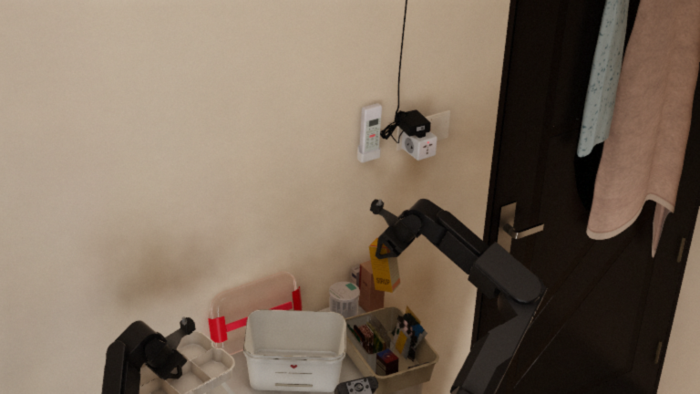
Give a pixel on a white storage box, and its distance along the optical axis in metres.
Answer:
(268, 351), 3.133 metres

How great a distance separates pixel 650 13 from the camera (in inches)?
132.36

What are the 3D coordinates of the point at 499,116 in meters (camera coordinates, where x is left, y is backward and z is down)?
(-0.406, -3.312, -0.218)

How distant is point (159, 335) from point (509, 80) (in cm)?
120.4

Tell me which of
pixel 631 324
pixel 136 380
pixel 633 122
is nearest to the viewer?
pixel 136 380

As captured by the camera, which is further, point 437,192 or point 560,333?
point 560,333

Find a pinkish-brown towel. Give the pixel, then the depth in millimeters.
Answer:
[648,68], 3426 millimeters

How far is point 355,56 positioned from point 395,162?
36.6cm

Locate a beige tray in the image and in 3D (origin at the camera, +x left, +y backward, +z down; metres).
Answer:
(406, 378), at (-0.140, -3.011, 0.447)

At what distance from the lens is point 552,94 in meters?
3.402

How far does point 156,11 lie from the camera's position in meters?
2.568

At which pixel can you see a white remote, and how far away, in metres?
(373,140), 3.067 metres

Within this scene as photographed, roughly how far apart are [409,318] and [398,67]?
0.641 m

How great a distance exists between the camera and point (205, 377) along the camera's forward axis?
2.757 m

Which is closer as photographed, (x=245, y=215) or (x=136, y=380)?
(x=136, y=380)

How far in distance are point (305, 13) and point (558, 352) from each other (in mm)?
1750

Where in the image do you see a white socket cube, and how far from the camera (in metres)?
[422, 150], 3.087 metres

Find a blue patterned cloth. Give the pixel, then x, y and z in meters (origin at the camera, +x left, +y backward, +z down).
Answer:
(607, 47), at (-0.703, -3.343, -0.407)

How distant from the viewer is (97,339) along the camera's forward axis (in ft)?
9.568

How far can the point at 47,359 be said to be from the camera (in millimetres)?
2862

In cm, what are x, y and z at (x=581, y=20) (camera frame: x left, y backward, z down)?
(-62.6, -331.6, -47.8)

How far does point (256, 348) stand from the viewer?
10.255 feet

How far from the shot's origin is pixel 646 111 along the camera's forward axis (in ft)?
11.440
